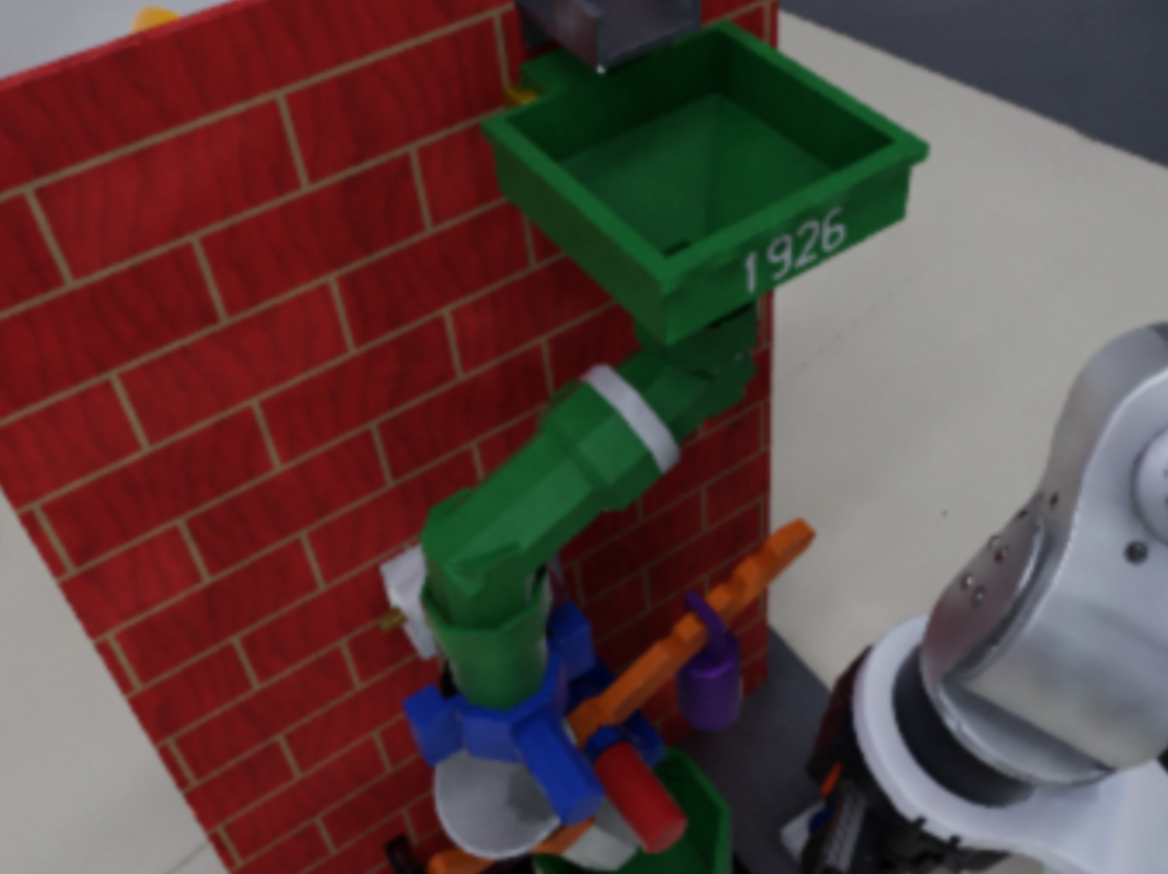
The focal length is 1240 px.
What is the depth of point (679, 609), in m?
0.440
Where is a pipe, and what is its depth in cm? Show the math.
Location: (502, 678)
Edge pixels: (439, 644), (545, 635)
Apparent span = sqrt((545 - 439)**2 + (644 - 635)**2) = 106 px
True span ~ 2.5 cm
Depth = focal length * true span / apparent span = 1240 * 2.5 / 106 = 29.2 cm
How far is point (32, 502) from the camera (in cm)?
26.4
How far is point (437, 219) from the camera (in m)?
0.286
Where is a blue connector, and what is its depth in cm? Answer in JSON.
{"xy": [492, 741], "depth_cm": 30.8}
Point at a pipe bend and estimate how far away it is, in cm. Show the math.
Location: (478, 530)
Edge pixels: (435, 597), (645, 403)
Apparent span = sqrt((645 - 435)**2 + (597 - 403)**2) = 286 px
True span ~ 6.4 cm
Depth = focal length * true span / apparent span = 1240 * 6.4 / 286 = 27.7 cm
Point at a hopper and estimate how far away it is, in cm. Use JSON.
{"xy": [682, 215], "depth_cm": 28.5}
